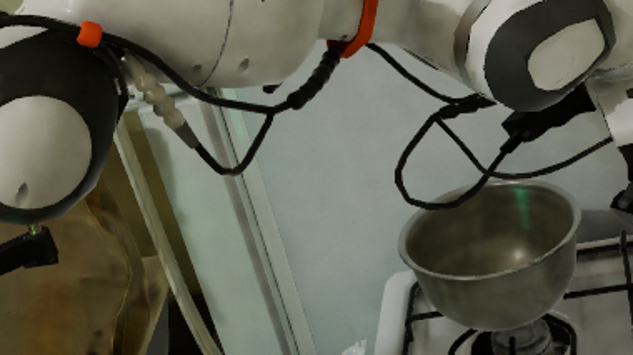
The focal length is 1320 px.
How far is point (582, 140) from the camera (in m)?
1.418
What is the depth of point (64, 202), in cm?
77.9
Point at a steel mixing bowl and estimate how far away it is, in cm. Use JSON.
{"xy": [510, 237], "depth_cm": 134.3}
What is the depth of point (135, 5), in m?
0.818
